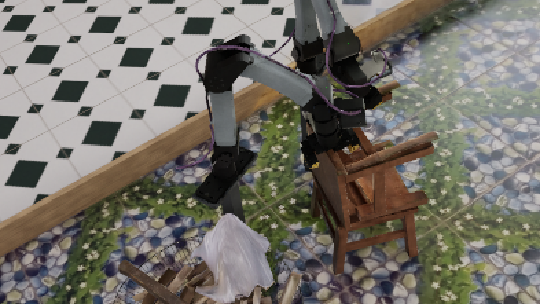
Which one is deeper in the image, the translucent plastic bag seen at [226, 259] or the brown stool seen at [407, 220]? Answer in JSON.
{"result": "brown stool"}
Please give distance of the translucent plastic bag seen at [226, 259] from the brown stool seen at [407, 220]. (in metres) No need to be exact. Answer in JSON.
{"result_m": 0.6}
Find the real distance, not the image one, between point [128, 81] and point [228, 204]. (in metres) No need to be exact. Answer in JSON.
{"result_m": 1.0}
Point [349, 235] and point [366, 18]: distance, in metres? No need to be exact. Answer in JSON.
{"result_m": 1.0}
